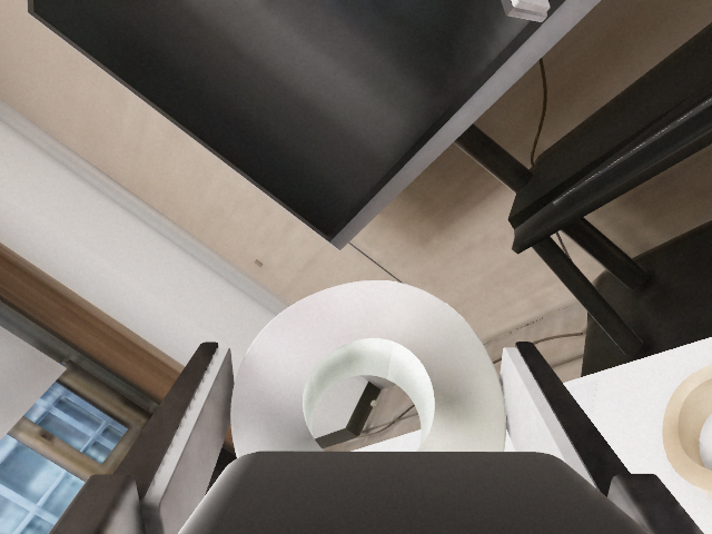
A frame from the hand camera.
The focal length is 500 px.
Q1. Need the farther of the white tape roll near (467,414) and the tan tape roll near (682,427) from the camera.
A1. The tan tape roll is the more distant one.

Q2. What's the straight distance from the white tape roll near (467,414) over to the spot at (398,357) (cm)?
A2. Straight line: 2.4 centimetres.

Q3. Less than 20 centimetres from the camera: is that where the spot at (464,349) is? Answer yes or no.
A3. yes

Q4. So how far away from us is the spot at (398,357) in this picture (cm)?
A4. About 13.4 centimetres.

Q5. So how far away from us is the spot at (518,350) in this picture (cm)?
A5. Around 12.1 centimetres.

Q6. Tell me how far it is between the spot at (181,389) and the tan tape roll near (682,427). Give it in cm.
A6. Looks like 39.1 centimetres.

